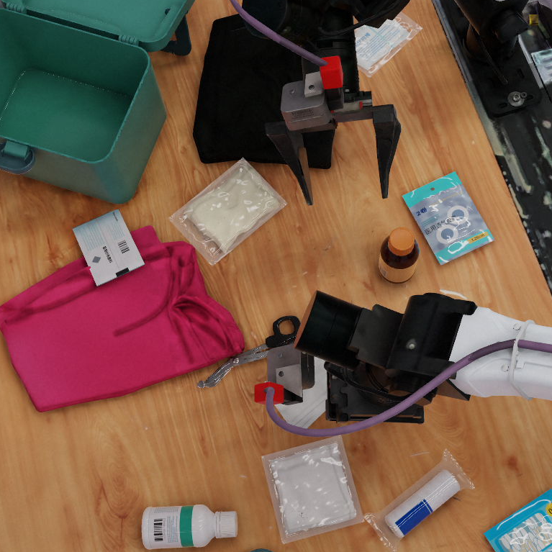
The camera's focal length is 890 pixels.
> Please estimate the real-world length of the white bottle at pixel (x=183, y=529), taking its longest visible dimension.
7.9 cm
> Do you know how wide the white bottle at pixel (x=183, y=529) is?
4.4 cm
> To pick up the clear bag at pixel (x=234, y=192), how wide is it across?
8.3 cm
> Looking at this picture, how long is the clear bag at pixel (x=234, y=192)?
12.1 cm
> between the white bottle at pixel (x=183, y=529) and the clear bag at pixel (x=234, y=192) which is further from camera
the clear bag
